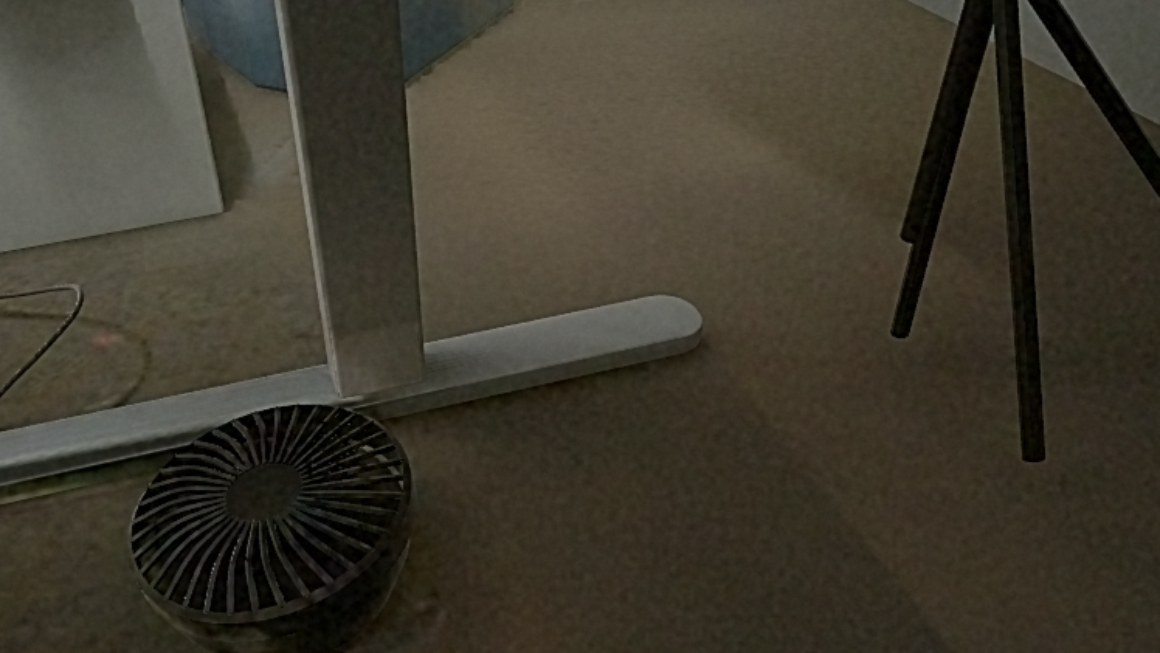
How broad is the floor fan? 196 mm
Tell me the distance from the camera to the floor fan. 696 mm
